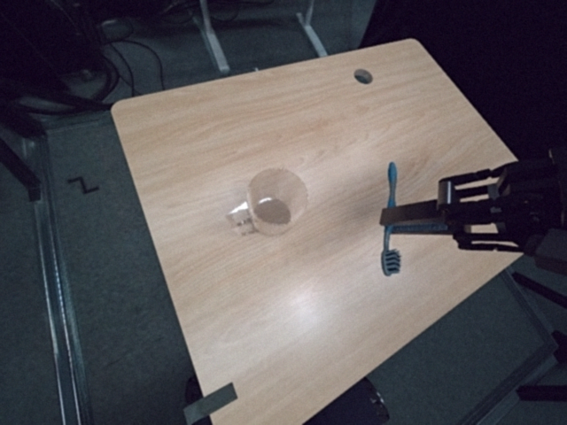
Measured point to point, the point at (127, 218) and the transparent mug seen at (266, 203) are 89.5 cm apart.
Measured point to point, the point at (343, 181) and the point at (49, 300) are 113.2 cm apart.
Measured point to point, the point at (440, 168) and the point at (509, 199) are 34.6 cm apart.
